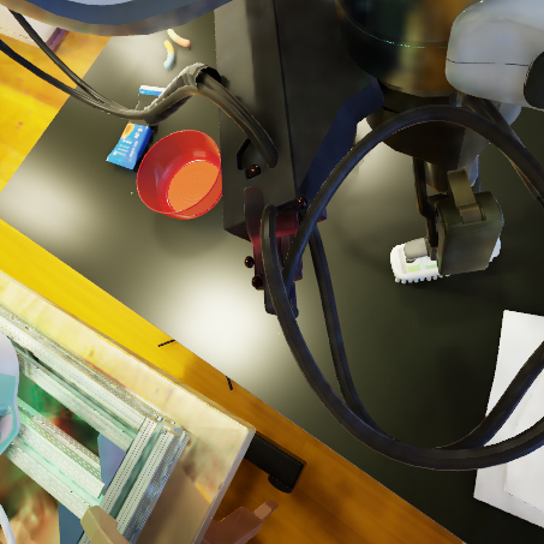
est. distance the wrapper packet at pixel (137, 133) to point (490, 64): 577 mm.
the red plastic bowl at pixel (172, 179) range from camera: 580 mm.
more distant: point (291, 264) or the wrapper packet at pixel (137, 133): The wrapper packet at pixel (137, 133).
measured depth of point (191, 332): 505 mm.
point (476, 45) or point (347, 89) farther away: Point (347, 89).
